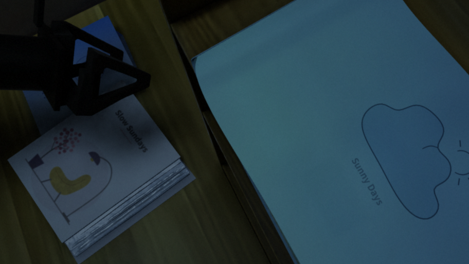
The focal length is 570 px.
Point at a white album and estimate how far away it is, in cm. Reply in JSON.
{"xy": [104, 199], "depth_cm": 71.5}
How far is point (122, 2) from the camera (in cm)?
86.0
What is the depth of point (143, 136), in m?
0.73
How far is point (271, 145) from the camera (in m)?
0.36
